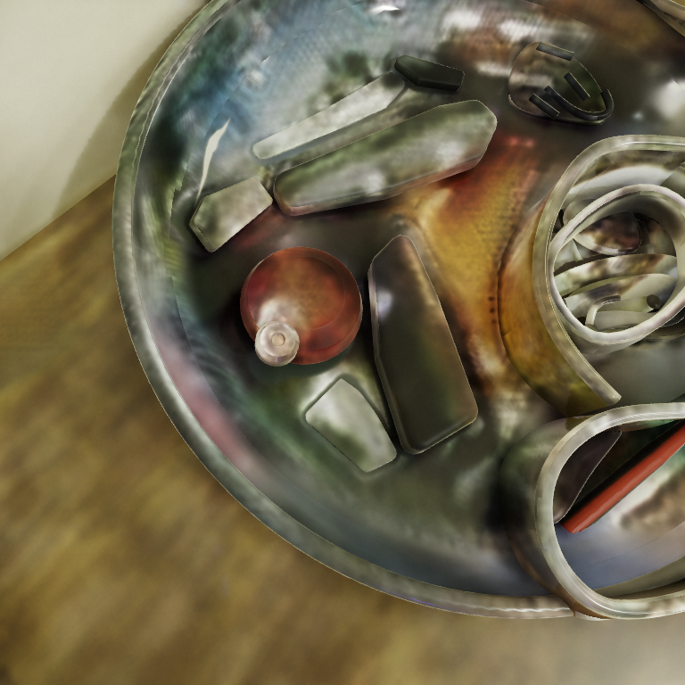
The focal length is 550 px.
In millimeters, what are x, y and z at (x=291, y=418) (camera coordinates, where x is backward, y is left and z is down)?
(-203, 19, 28)

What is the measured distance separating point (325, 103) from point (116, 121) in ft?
0.297

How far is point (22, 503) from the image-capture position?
206 millimetres

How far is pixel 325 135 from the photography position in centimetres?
24.3

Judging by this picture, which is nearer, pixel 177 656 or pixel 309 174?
pixel 177 656

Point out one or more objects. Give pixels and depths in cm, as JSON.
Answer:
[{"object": "pale angular block", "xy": [235, 212], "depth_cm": 21.7}, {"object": "dark angular block", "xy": [423, 350], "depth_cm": 20.9}, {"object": "red dome", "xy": [284, 313], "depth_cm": 19.3}, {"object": "small four-sided chunk", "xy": [356, 442], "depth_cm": 20.5}, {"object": "long grey-green block", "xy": [397, 156], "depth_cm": 23.4}]

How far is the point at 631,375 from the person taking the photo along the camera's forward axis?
0.226m

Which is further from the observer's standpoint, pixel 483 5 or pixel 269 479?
pixel 483 5

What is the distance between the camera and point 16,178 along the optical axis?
8.36 inches

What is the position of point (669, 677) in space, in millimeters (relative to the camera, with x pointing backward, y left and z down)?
(-207, -123, 126)

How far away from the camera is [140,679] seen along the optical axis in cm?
19.3

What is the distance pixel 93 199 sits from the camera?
0.796ft

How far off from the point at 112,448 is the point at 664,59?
294 millimetres

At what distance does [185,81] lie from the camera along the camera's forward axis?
20.9cm

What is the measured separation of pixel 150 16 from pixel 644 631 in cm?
30.0

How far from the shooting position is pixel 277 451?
0.193 meters

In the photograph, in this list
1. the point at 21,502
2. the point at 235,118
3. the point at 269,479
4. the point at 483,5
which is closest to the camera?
the point at 269,479

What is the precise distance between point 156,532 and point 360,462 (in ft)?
0.269
